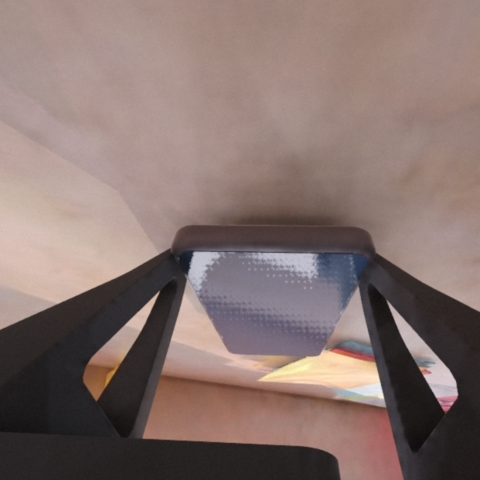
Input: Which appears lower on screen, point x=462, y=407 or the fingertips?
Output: point x=462, y=407
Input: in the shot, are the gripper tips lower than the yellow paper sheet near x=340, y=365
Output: no
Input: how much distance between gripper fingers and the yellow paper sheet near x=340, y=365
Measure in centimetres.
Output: 22.3
